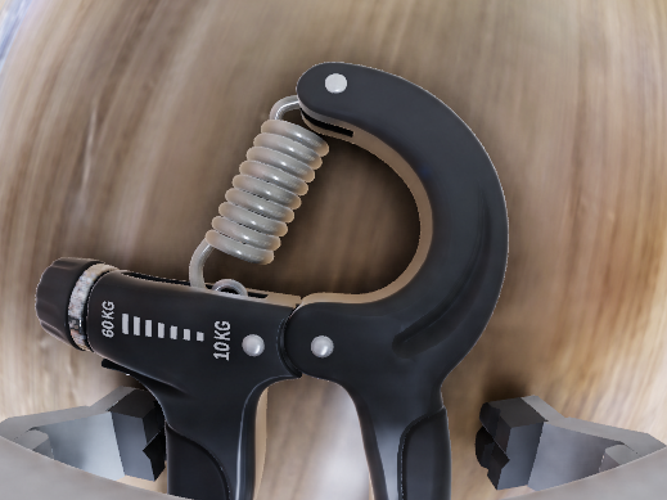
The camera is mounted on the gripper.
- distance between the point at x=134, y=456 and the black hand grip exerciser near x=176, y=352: 3.2 cm
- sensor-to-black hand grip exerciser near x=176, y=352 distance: 6.4 cm
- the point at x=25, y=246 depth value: 8.2 cm
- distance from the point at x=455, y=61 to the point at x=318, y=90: 4.1 cm
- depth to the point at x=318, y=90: 6.4 cm
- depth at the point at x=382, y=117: 6.4 cm
